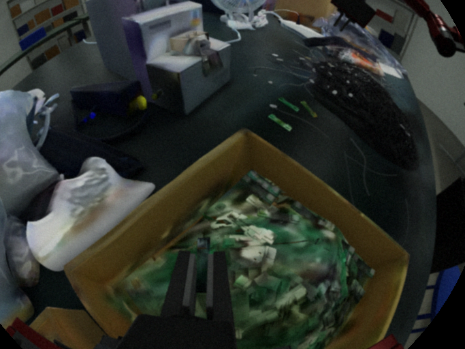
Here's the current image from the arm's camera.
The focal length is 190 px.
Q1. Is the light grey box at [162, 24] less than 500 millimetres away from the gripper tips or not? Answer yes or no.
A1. Yes

